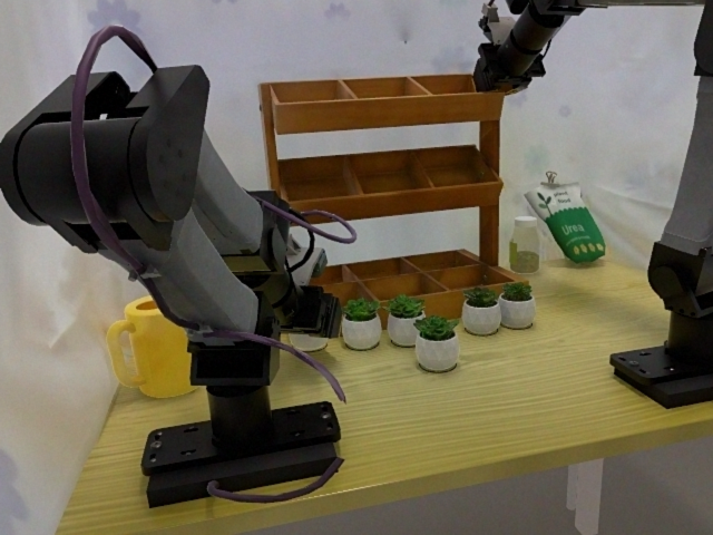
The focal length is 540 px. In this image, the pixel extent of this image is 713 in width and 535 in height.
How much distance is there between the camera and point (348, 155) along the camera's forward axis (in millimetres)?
960

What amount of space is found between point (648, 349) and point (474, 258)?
0.434 meters

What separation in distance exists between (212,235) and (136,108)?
0.608ft

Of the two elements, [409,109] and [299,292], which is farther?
[409,109]

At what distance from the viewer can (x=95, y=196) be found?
304 millimetres

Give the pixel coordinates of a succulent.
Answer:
[477,304]

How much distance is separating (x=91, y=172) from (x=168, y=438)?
0.357 metres

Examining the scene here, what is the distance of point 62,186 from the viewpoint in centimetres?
30.2

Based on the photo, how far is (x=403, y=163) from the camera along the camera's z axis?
1001 millimetres

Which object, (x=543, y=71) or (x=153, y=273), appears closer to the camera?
(x=153, y=273)

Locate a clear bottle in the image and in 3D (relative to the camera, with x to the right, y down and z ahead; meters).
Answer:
(526,259), at (0.351, -0.017, 1.109)

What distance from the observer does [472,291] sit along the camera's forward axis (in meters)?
0.864

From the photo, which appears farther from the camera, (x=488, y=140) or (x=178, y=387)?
(x=488, y=140)

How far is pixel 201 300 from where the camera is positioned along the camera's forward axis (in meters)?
0.431

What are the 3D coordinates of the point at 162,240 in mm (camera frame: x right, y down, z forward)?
(-123, -17, 338)

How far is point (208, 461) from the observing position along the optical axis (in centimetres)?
53.0

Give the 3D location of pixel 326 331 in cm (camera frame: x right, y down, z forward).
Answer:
(-3.9, 8.5, 71.3)

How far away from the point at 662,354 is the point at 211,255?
0.574 m

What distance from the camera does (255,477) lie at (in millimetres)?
517
